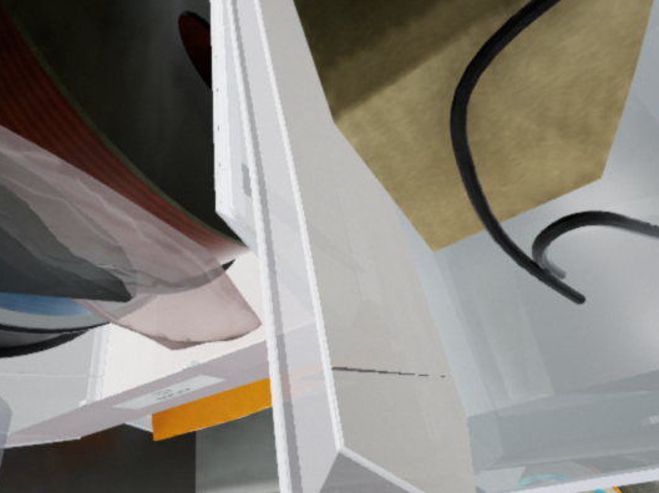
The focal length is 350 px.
Q1. What's the depth to the black wire at (515, 24)? Round it.
A1. Its depth is about 0.07 m.

Q2. I need to know which of point (158, 207) and point (272, 441) is farther from the camera.
A2. I think point (272, 441).

Q3. Say how far point (272, 441) is from point (391, 111). Round it.
A3. Around 0.34 m, point to point.

Q4. How far is point (370, 87) from where the picture was taken? Round it.
A4. Around 0.10 m.

